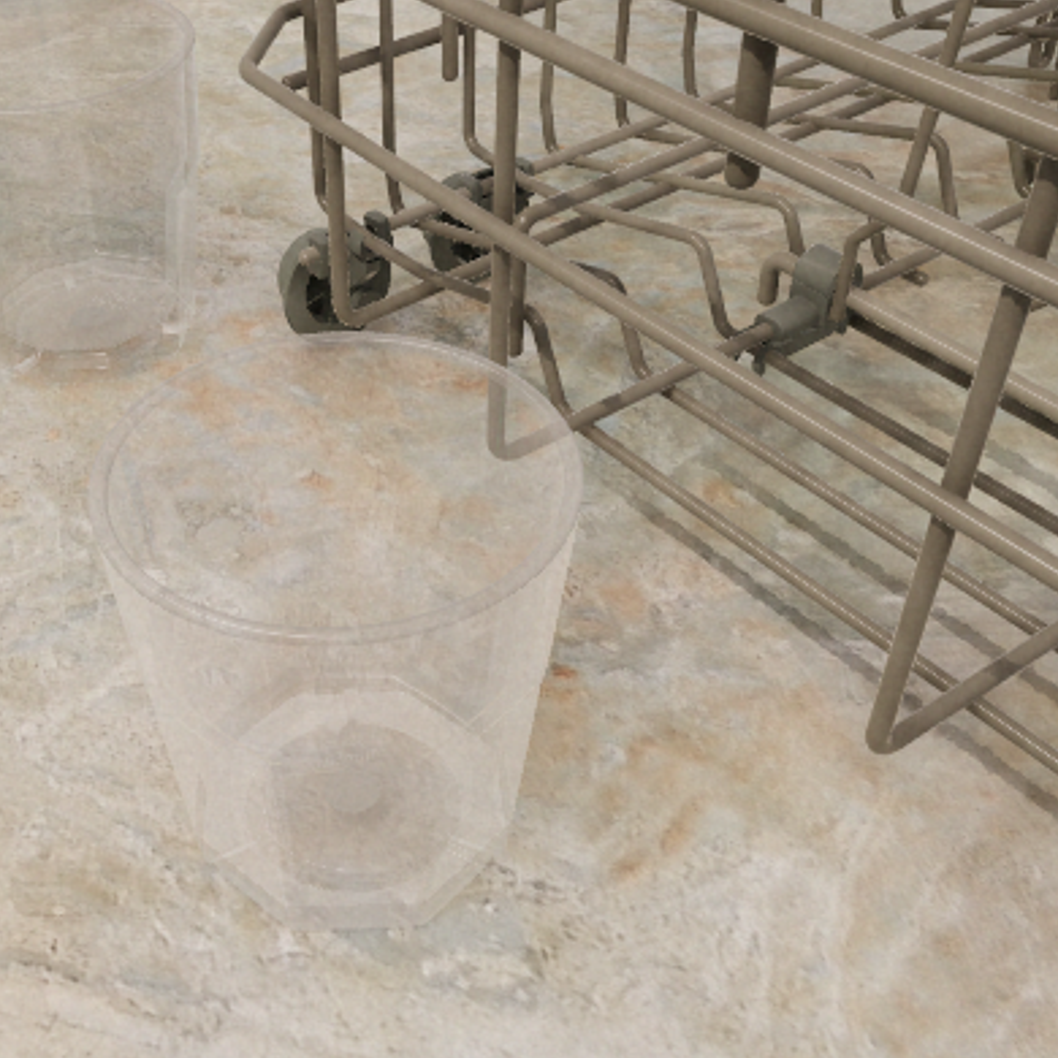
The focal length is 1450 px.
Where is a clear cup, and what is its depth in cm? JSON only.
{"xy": [280, 663], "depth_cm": 21.9}
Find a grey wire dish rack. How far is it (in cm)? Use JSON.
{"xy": [354, 283], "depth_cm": 40.7}
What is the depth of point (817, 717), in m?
0.316
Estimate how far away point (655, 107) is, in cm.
23.2
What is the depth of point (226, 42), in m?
0.611
